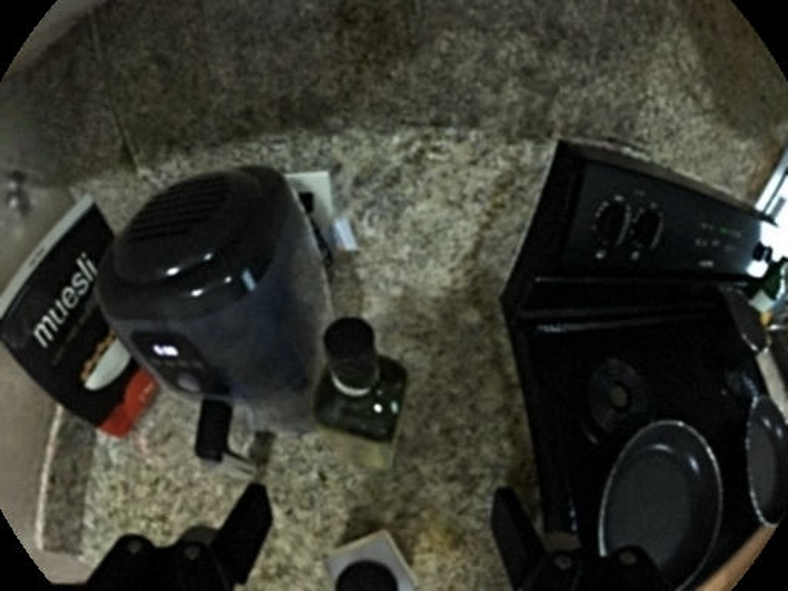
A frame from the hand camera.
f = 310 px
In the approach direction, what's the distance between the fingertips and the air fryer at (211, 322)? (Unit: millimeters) Approx. 101 millimeters.
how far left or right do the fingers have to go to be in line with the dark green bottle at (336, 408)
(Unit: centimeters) Close to 3.8 centimeters left.
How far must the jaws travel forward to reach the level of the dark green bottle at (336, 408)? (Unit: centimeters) Still 10.7 centimeters.
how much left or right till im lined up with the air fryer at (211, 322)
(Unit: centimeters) Something like 13.4 centimeters left.
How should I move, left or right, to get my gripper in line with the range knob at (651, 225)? Right, no doubt.
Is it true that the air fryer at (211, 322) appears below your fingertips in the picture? No.
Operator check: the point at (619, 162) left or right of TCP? Pretty sure it's right.
